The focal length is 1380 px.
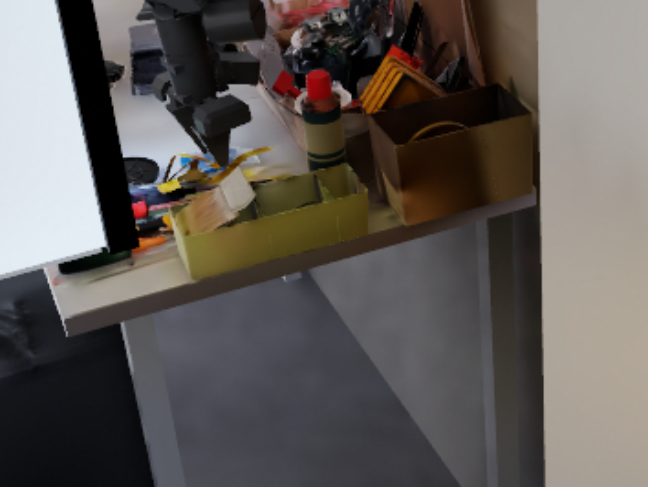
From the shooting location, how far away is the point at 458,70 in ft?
5.912

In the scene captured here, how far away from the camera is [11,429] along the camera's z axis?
1717mm

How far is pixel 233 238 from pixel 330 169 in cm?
16.8

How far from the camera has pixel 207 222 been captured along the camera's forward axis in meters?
1.618

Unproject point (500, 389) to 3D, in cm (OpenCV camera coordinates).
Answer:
(24.5, 20.2, 192.0)

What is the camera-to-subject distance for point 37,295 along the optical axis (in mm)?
1820

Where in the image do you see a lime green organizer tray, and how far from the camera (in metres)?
(271,207), 1.704 metres

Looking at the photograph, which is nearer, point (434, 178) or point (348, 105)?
point (434, 178)

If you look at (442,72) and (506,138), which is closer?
(506,138)

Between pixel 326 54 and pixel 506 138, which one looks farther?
pixel 326 54

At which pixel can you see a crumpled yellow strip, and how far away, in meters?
(194, 162), 1.789 meters

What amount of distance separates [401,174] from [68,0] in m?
0.572

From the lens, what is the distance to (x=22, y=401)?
170.5cm

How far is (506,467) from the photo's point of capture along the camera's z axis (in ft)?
6.555

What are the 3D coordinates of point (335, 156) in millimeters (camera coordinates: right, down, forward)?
(15, -107, 1706)

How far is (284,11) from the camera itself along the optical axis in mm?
2085

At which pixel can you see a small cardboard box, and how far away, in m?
(473, 173), 1.681 m

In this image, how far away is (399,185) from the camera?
1.659m

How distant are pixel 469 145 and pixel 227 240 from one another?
312mm

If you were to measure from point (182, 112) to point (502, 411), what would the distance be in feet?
2.022
